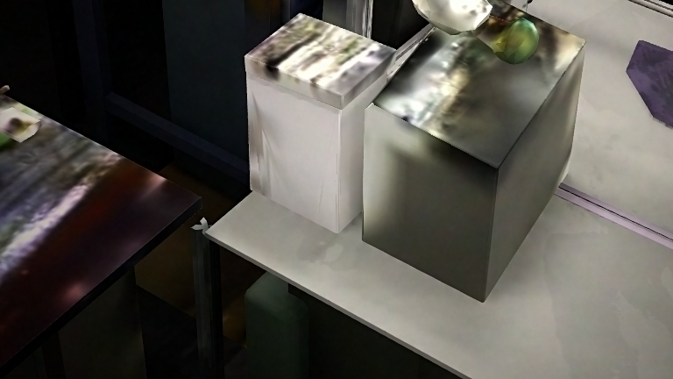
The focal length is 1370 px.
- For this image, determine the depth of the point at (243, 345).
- 3.30 metres
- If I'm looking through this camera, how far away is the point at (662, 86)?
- 2.85 metres
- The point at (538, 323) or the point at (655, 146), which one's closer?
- the point at (538, 323)
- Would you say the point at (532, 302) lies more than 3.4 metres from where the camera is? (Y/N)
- N
